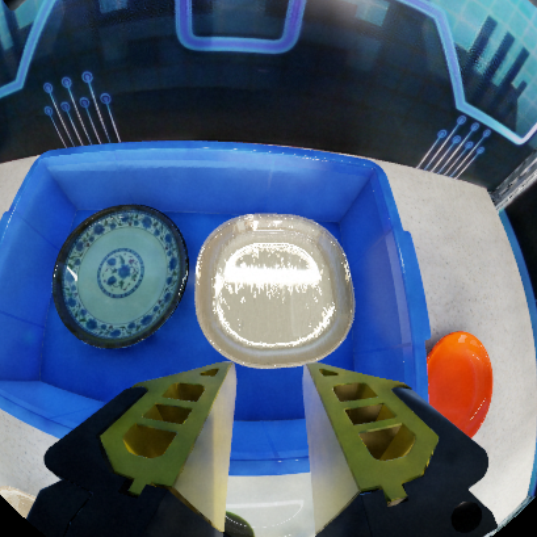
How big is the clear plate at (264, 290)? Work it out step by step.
Actual size ≈ 14.3 cm
Edges: (195, 290), (352, 290)
Size in pixels = 352 − 195 = 157 px
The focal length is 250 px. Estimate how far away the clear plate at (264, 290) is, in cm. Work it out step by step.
Distance = focal length × actual size / size in pixels = 250 × 14.3 / 157 = 22.8 cm
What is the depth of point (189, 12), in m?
0.17
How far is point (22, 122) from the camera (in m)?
0.23
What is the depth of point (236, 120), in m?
0.31
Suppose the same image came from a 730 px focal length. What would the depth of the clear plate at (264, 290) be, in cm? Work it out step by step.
Distance = focal length × actual size / size in pixels = 730 × 14.3 / 157 = 66.5 cm
